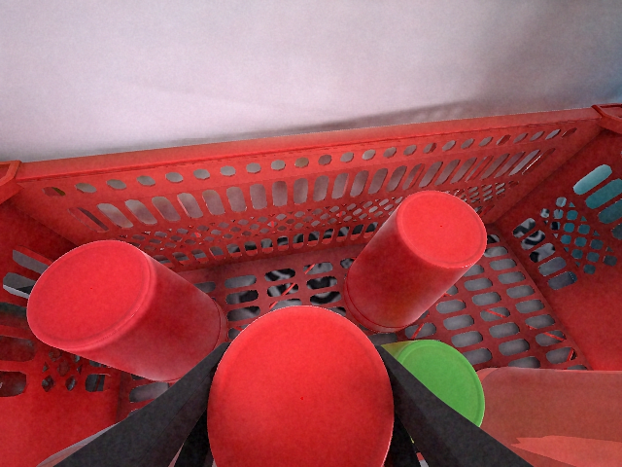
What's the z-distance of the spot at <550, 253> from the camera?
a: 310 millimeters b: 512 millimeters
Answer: a
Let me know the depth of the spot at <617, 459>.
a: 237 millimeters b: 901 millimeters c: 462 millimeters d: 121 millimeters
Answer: d
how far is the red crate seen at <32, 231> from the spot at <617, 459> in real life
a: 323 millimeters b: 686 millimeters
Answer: a
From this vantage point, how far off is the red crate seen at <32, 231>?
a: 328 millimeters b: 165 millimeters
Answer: b
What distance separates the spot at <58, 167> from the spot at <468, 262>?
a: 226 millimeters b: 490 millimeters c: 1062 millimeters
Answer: a
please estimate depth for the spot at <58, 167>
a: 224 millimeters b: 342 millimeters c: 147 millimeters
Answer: c
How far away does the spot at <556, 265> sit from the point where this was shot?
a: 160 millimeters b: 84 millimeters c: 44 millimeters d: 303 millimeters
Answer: d
